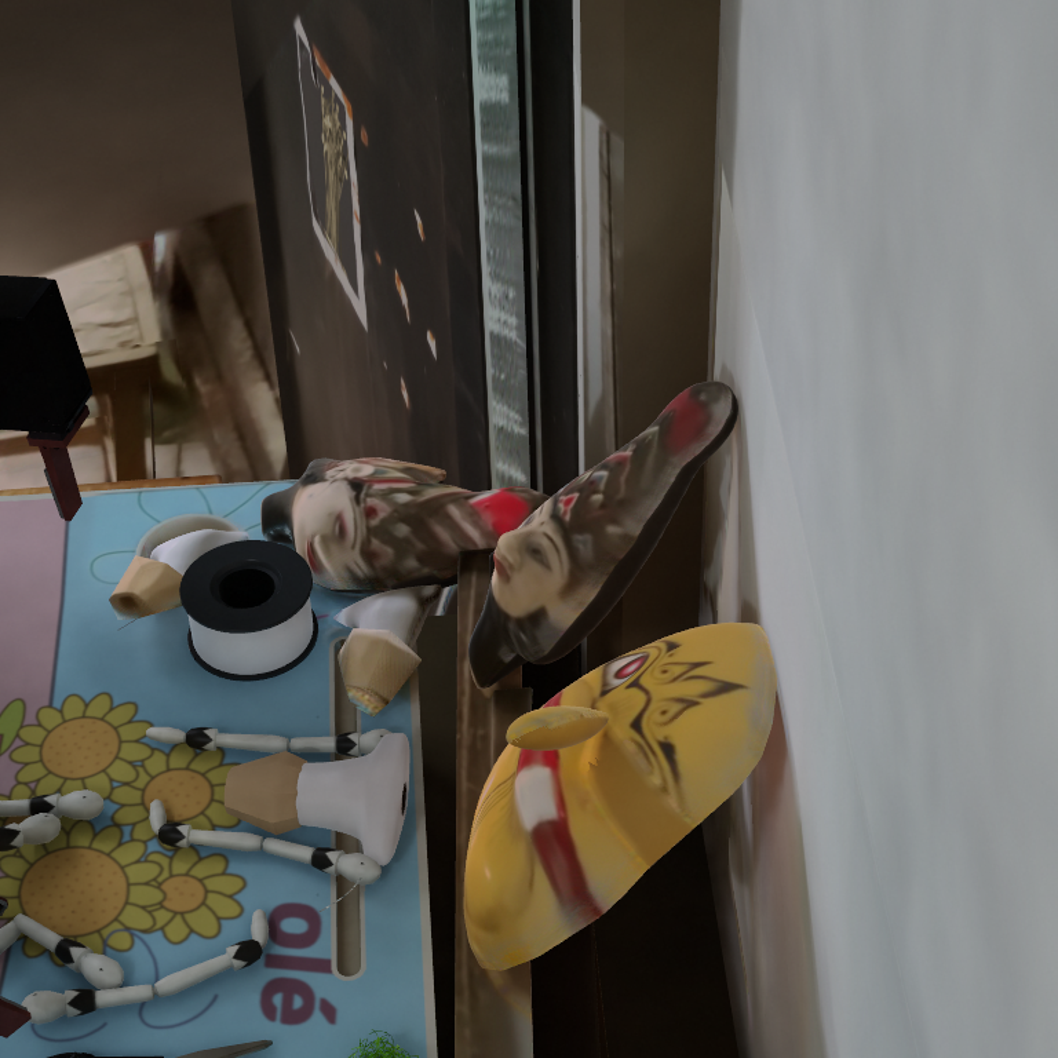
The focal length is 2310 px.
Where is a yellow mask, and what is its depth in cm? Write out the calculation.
Position in the image: (548, 803)
Edges: (464, 905), (762, 627)
Size in the image = sqrt((762 - 464)^2 + (905 - 627)^2) = 408 px
Physical size: about 21.9 cm
Distance = focal length * physical size / size in the image = 2310 * 21.9 / 408 = 124.0 cm
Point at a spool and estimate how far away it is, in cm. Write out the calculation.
Position in the image: (219, 594)
Edges: (238, 541), (261, 680)
Size in the image = sqrt((261 - 238)^2 + (680 - 541)^2) = 141 px
Physical size: about 9.6 cm
Distance = focal length * physical size / size in the image = 2310 * 9.6 / 141 = 157.3 cm
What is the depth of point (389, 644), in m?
1.460
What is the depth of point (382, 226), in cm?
172.8
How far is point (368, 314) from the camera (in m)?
1.845
